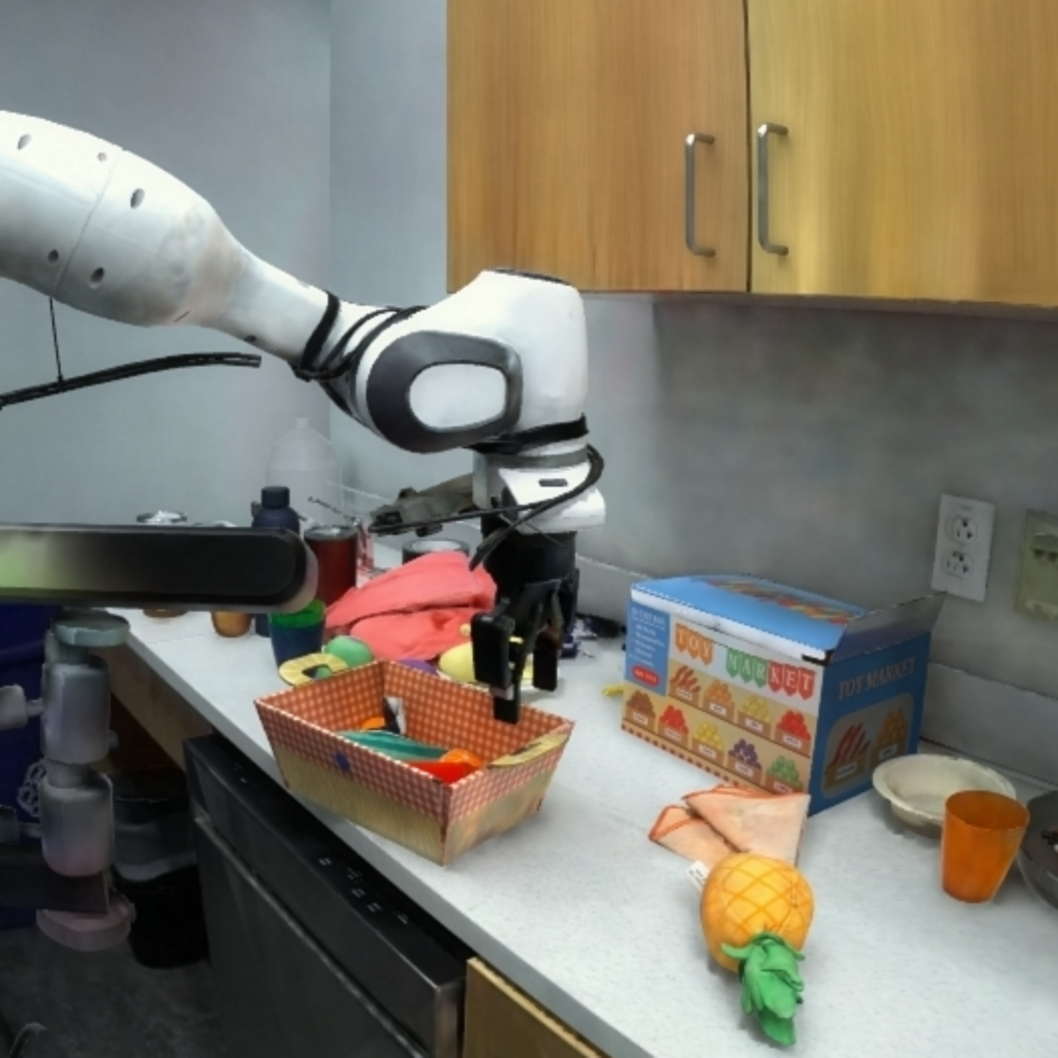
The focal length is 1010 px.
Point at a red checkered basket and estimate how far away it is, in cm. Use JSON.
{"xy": [425, 825], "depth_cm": 84.5}
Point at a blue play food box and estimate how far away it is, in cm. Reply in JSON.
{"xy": [825, 690], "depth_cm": 89.2}
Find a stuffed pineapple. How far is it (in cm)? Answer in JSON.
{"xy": [763, 948], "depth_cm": 63.4}
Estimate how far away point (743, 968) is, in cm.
63.9
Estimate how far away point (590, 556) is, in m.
1.57
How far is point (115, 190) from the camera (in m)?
0.58
